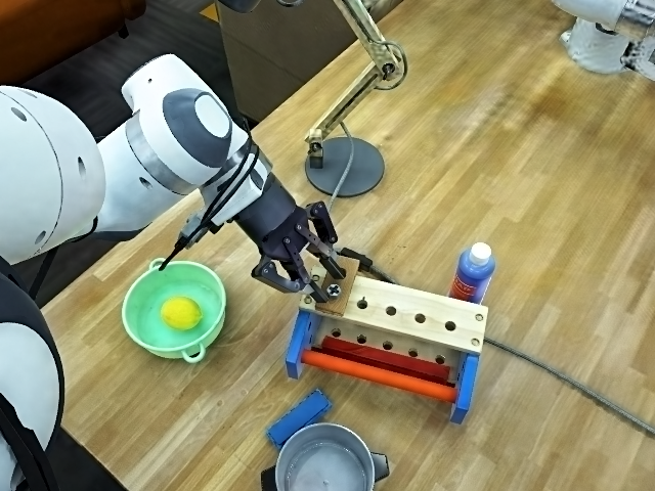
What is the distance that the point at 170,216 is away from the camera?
40.92 inches

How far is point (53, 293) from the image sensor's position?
72.40 inches

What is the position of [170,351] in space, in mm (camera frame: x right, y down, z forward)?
(-224, 151, 831)

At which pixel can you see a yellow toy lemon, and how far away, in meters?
(184, 315), 0.869 meters

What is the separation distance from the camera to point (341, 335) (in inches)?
34.91

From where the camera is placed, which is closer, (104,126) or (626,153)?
(626,153)

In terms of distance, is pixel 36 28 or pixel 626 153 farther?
pixel 36 28

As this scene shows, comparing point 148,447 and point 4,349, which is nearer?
point 4,349

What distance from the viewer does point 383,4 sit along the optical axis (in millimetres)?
1342

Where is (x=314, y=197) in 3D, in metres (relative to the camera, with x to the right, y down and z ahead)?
(-0.023, -0.086, 1.057)

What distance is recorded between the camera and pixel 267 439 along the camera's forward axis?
810 millimetres

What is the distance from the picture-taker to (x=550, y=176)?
1075 mm

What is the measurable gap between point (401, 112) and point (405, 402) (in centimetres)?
60.6

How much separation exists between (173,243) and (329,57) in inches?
29.57

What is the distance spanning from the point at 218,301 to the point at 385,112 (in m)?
0.528

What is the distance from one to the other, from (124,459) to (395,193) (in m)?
0.617

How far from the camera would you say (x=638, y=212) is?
3.357 ft

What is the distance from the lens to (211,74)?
2434mm

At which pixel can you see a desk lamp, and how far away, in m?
[337, 152], 1.108 m
